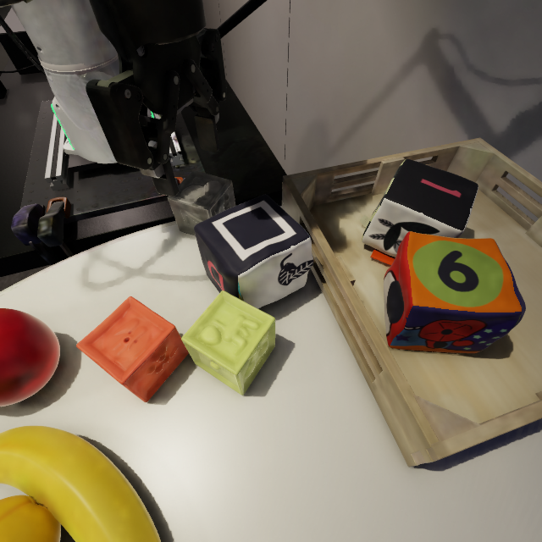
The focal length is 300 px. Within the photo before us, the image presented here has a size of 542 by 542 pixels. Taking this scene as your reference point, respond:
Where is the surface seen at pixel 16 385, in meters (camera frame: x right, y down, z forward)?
(-0.190, 0.086, 0.223)

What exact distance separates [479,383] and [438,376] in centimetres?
3.4

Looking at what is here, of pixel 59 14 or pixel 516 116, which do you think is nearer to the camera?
pixel 59 14

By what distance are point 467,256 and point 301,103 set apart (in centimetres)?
159.9

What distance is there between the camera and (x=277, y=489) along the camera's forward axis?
0.214 meters

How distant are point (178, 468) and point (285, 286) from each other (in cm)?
16.9

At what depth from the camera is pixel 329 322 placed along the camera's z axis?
29.4 centimetres

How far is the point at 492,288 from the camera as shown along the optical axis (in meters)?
0.217

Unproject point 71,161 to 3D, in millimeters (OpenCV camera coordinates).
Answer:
(-348, -191, 521)

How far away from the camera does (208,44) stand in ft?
0.849

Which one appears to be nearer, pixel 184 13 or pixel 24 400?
pixel 184 13

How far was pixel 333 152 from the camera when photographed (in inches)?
55.35

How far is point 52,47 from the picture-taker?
1.306 feet

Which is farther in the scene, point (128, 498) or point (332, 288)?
point (332, 288)

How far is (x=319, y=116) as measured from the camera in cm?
143.0

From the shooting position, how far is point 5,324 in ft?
0.728

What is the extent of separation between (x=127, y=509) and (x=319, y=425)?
0.462 feet
